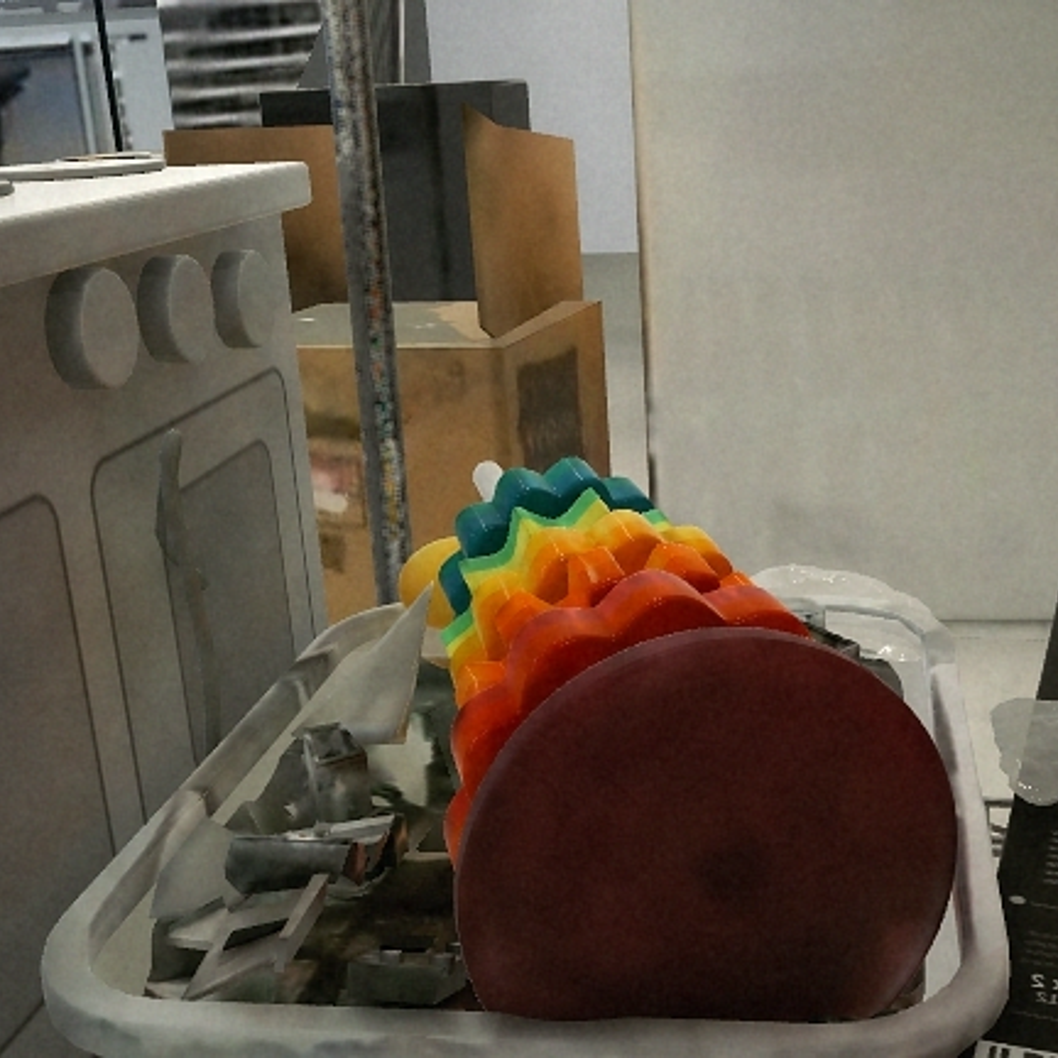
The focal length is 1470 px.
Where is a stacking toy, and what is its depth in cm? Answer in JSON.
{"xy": [593, 841], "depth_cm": 40.2}
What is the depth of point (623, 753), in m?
0.401
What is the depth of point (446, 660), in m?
0.736
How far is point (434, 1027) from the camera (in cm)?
41.9
